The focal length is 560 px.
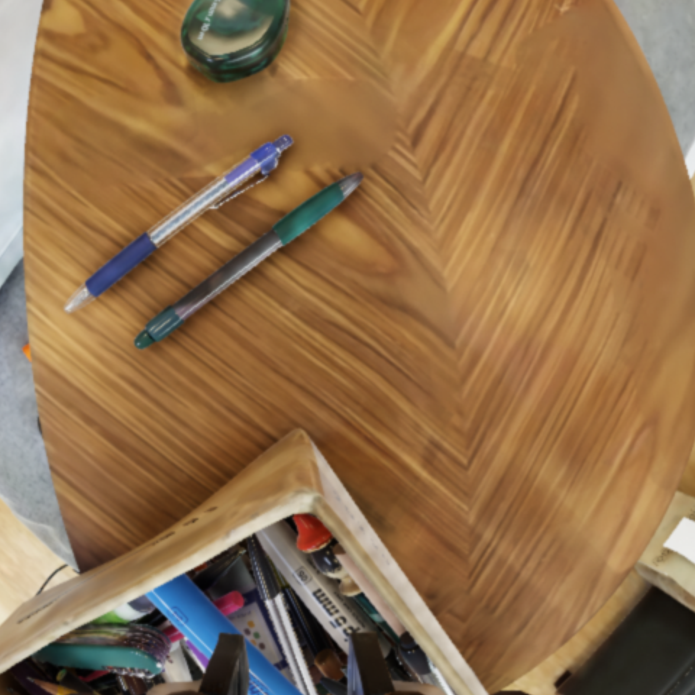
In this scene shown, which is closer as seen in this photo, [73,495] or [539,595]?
[73,495]

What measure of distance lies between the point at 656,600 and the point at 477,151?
145.2cm

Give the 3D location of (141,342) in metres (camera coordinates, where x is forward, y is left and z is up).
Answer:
(0.252, 0.098, 0.002)

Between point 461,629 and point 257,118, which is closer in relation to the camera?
point 257,118

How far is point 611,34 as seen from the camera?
0.282 metres

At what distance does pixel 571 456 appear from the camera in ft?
0.939

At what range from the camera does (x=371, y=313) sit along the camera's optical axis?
271 mm

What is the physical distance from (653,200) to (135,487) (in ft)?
1.081

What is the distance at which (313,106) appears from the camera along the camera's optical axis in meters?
0.265

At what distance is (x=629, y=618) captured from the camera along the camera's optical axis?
126.8 cm

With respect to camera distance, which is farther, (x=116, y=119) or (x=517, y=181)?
(x=517, y=181)

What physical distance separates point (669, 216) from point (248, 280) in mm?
247

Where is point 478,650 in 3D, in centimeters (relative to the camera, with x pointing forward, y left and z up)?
(28.5, -7.9, -17.6)

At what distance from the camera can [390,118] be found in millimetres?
269

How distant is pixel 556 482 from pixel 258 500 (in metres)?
0.183

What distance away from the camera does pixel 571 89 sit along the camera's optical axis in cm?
28.0

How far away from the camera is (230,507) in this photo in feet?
0.615

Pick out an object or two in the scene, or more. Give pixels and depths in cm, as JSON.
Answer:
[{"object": "teal pocket knife", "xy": [136, 653], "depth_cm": 19.4}, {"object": "pen", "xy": [329, 194], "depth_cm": 25.7}]
